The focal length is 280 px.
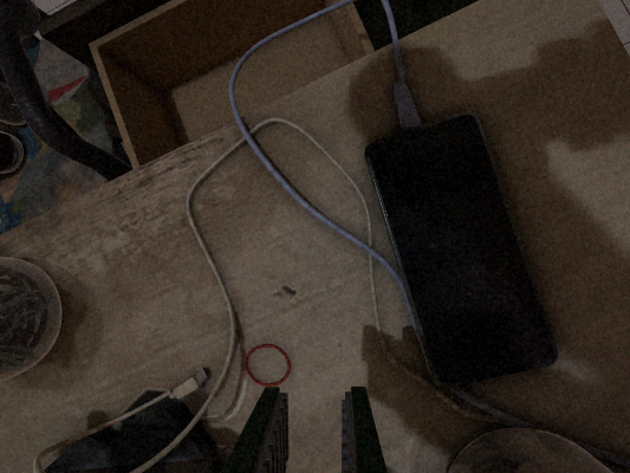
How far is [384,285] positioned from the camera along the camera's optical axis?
7.32 inches

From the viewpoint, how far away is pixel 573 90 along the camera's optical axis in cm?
16.7

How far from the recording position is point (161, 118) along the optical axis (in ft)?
1.256

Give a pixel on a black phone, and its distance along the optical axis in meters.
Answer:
[479,302], 0.163 meters

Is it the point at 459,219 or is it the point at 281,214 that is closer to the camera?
the point at 459,219

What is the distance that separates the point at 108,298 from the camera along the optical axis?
22.7cm

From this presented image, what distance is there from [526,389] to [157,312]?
0.859 ft

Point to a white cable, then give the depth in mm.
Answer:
(206,252), 209 mm

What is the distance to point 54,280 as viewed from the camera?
23.6 cm

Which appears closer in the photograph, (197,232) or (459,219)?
(459,219)

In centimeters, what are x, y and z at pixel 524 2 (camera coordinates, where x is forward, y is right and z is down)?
(17.5, 14.4, -16.0)

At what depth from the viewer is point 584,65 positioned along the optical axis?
0.545ft

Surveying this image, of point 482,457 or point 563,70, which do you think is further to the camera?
point 563,70

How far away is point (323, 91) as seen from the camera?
20.0 cm

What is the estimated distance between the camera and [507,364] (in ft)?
0.520

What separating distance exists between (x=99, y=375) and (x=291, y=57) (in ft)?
1.308

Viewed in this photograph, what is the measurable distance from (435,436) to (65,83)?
36.89 inches

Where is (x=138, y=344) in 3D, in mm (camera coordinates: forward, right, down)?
(220, -130, 81)

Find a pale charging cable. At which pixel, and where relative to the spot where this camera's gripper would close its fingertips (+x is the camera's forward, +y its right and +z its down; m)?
(300, 24), offset (0.158, -0.011, -0.248)

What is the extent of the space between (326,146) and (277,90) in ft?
0.747
